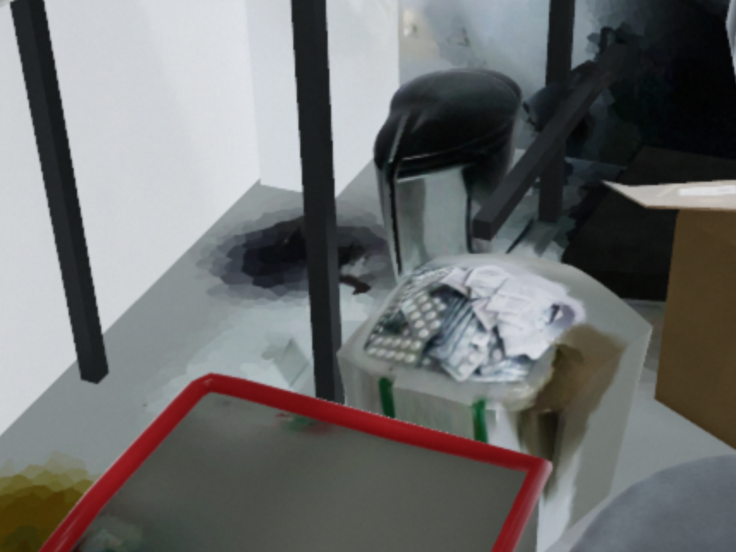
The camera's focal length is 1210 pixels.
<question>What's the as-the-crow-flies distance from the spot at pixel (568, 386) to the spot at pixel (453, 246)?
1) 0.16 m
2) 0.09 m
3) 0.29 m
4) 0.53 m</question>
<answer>4</answer>
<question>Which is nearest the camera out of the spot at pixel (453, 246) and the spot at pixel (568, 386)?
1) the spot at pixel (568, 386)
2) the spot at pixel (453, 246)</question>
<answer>1</answer>
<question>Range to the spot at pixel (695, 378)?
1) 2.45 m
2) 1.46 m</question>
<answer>2</answer>
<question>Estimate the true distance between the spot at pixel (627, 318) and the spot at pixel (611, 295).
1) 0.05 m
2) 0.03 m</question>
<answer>1</answer>
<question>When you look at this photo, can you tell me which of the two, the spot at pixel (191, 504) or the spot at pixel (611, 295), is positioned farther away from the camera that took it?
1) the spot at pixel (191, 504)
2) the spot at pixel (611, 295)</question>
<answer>2</answer>
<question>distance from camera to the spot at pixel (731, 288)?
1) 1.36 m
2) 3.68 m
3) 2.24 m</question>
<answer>1</answer>
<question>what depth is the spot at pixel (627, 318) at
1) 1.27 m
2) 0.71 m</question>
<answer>1</answer>
